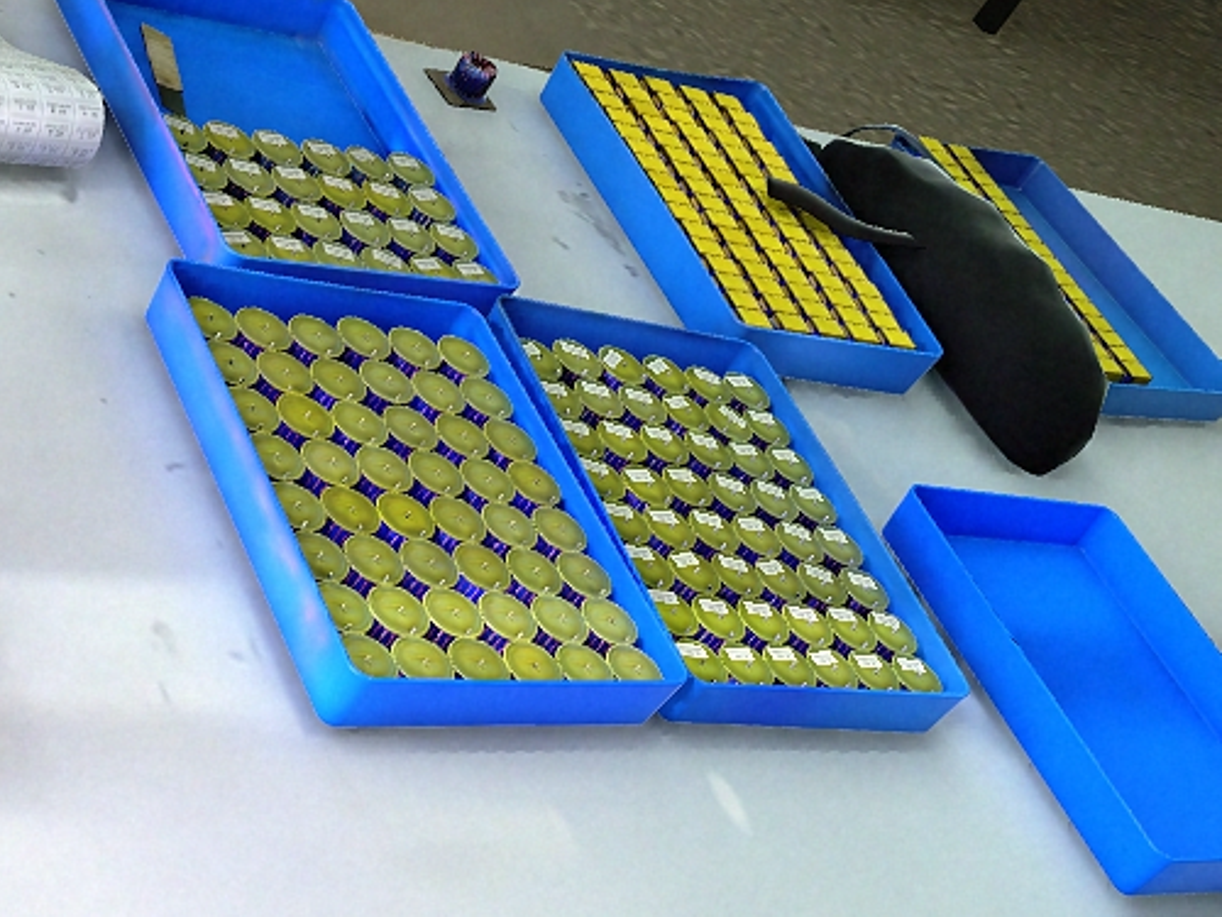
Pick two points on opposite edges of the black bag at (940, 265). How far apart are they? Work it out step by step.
True size ≈ 32.0 cm
Opposite edges: (828, 142), (1092, 432)
Size in the image = √((1092 − 828)² + (432 − 142)²) = 392 px
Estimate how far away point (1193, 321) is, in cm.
217.2
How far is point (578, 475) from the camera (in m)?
1.39
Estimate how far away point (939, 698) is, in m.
1.40
